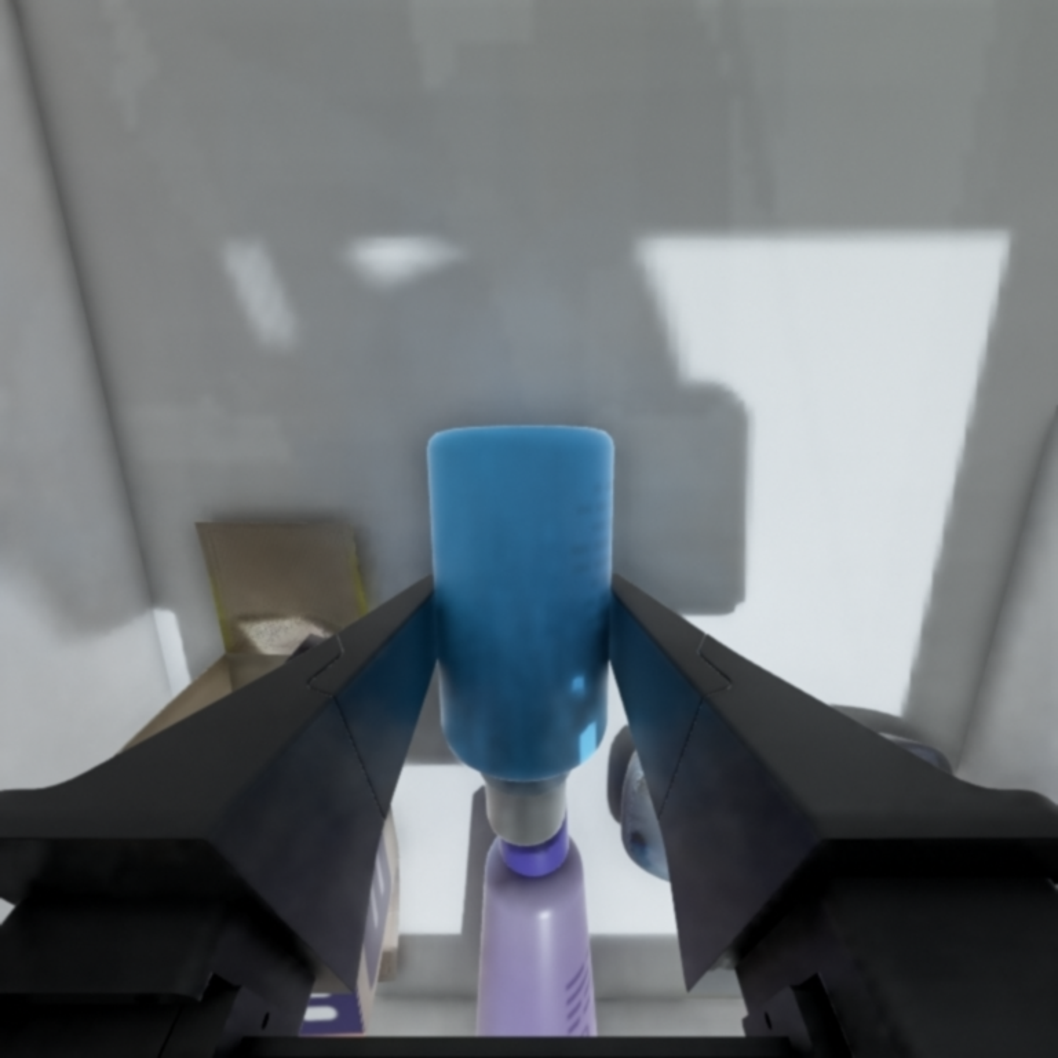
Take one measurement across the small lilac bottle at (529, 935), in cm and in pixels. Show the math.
Real size ≈ 3.5 cm
Opposite edges: (481, 935), (588, 935)
Apparent size = 588 - 481 = 107 px
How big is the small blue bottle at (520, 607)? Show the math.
Real size ≈ 7.3 cm
Opposite edges: (520, 426), (520, 781)
Apparent size = 781 - 426 = 355 px
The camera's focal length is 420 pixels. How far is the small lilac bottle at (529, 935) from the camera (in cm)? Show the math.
Depth = focal length · real size / apparent size = 420 · 3.5 / 107 = 13.7 cm
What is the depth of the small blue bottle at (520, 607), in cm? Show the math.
Depth = focal length · real size / apparent size = 420 · 7.3 / 355 = 8.6 cm
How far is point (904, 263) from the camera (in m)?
0.112
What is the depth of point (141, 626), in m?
0.133
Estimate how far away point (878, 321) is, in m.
0.115
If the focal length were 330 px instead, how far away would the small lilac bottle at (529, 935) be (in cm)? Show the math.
Depth = focal length · real size / apparent size = 330 · 3.5 / 107 = 10.8 cm
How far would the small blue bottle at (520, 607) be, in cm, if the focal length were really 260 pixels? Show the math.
Depth = focal length · real size / apparent size = 260 · 7.3 / 355 = 5.3 cm
